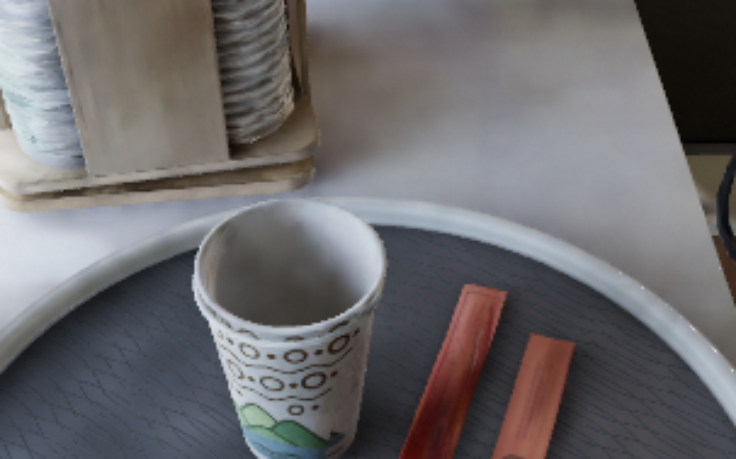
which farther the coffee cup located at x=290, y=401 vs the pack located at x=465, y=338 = pack
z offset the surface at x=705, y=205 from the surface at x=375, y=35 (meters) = 1.14
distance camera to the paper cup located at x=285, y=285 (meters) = 0.57
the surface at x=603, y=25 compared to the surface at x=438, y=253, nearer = surface at x=438, y=253
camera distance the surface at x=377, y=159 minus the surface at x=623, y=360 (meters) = 0.17
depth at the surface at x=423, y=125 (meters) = 0.82
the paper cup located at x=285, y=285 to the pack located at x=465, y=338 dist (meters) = 0.12
